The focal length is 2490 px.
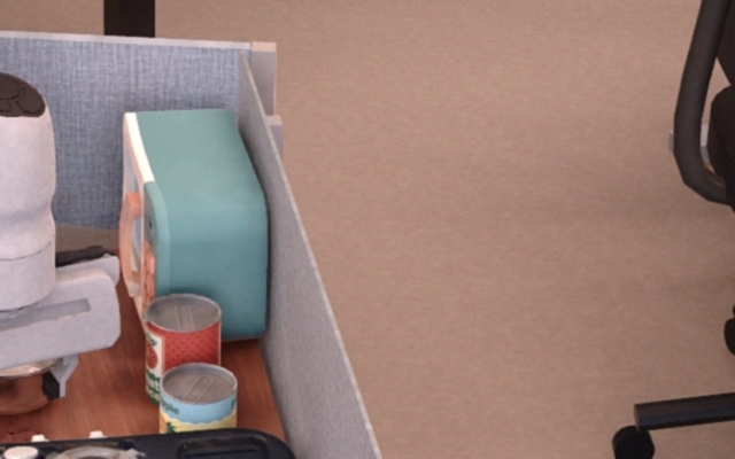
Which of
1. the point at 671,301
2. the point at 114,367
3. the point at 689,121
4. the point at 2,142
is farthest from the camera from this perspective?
the point at 671,301

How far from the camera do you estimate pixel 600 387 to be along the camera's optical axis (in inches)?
141.63

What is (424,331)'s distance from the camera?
12.199 ft

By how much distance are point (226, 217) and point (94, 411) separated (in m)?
0.205

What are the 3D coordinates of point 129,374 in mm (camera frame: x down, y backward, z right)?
(130, -2217, -213)

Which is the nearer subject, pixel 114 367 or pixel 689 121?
pixel 114 367

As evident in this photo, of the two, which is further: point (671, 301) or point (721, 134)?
point (671, 301)

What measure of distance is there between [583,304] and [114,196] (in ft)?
4.856

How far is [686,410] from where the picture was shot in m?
3.371

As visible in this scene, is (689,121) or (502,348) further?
(502,348)

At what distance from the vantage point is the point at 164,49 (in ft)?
7.802

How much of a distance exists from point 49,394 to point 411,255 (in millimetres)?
1870

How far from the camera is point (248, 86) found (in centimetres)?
230.8

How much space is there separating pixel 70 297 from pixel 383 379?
5.203ft

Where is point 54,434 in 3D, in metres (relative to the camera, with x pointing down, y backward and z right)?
(0.175, -2.127, -0.268)

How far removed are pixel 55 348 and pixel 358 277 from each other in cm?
181.8

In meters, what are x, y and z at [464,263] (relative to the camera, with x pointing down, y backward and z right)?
(0.053, -3.908, 0.153)

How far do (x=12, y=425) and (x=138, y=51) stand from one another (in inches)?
16.77

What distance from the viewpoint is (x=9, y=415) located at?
2.149 metres

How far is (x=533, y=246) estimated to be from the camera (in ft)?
13.015

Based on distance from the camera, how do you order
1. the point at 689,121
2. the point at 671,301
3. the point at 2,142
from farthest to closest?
the point at 671,301 > the point at 689,121 > the point at 2,142

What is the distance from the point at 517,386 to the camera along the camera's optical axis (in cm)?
359.1

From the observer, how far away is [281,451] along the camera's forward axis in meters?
2.035
